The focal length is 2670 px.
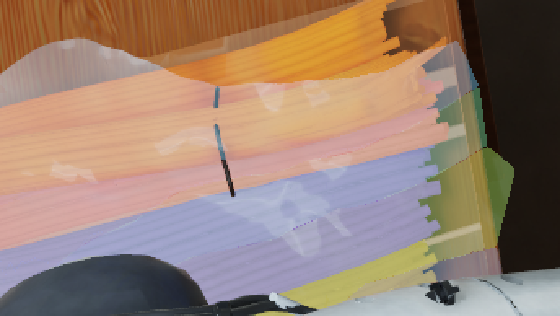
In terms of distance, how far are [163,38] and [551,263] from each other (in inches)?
29.59

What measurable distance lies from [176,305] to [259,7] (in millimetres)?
533

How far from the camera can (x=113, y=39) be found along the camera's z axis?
1608mm

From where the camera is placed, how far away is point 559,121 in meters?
2.303

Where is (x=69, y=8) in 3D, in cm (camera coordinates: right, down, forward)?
(-12.8, -9.0, 161.7)

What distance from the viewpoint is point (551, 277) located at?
1083 mm

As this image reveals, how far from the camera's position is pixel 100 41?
1609 mm

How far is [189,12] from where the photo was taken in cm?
160.7

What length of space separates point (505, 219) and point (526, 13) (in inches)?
7.23

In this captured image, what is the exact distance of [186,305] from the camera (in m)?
1.096

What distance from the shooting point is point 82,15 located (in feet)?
5.297

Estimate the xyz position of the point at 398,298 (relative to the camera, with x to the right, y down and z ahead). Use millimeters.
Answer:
(46, 55, 1054)

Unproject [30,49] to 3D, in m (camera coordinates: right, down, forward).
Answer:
(-0.151, -0.065, 1.613)

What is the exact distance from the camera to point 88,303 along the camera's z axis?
1.078 m

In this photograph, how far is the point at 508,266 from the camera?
2.278 meters
